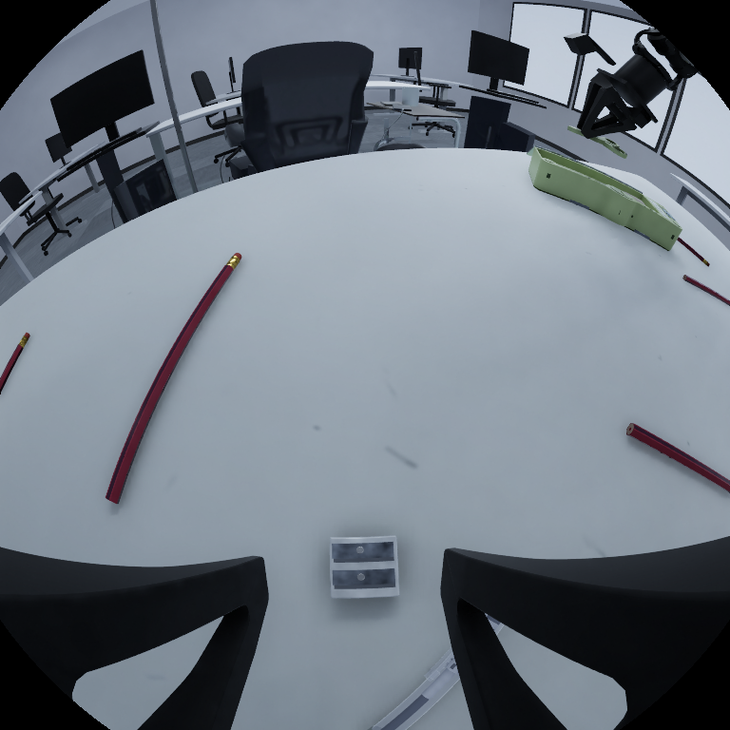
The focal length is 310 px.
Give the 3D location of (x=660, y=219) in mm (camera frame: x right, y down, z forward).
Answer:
(415, -205, 251)

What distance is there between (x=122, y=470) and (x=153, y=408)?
0.132 feet

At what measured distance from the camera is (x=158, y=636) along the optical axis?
0.071ft

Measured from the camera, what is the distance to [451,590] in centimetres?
5.4

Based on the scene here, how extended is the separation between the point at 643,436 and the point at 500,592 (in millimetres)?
171

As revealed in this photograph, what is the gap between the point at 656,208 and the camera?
0.865 ft

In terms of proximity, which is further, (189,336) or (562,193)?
(562,193)

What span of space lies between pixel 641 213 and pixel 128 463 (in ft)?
1.929

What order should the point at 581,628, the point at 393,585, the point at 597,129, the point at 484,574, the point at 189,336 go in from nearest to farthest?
the point at 581,628 → the point at 484,574 → the point at 393,585 → the point at 189,336 → the point at 597,129

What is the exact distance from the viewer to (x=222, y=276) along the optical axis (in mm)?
198

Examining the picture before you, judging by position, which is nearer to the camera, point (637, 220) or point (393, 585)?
point (393, 585)

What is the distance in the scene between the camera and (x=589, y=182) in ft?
0.906

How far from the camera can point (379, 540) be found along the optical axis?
10.2 cm

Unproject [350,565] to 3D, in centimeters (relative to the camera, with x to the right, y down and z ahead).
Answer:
(-0.5, 7.4, 9.7)

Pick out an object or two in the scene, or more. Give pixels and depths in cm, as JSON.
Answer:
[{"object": "silver pencil sharpener", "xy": [357, 564], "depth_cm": 9.7}, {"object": "green pencil case", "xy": [650, 223], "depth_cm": 26.6}, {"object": "red pencil", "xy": [207, 298], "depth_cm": 18.5}]

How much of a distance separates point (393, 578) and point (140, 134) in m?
1.617

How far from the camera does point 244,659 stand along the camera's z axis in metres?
0.040

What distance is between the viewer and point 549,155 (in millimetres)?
328
